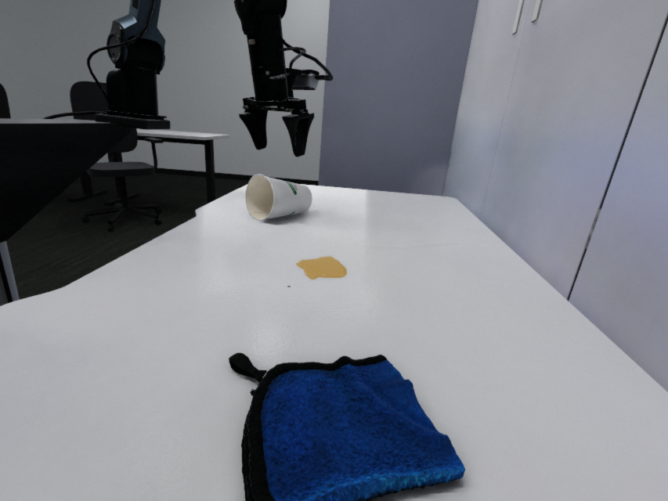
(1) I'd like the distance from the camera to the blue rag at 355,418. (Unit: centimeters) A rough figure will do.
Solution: The depth is 22 centimeters.
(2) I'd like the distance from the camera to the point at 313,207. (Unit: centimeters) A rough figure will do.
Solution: The depth is 80 centimeters.
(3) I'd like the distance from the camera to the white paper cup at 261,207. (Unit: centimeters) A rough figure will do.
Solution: The depth is 70 centimeters.
